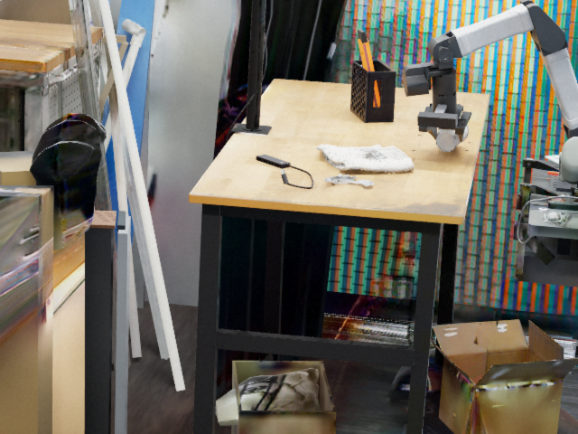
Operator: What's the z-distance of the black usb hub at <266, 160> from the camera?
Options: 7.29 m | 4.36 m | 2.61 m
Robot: 4.36 m
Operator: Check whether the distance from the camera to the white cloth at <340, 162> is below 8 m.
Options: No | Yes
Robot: Yes
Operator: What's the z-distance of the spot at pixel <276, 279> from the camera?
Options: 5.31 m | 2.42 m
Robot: 5.31 m
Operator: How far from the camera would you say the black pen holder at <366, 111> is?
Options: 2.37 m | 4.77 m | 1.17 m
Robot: 4.77 m
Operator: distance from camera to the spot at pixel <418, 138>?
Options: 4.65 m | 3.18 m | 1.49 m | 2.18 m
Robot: 4.65 m
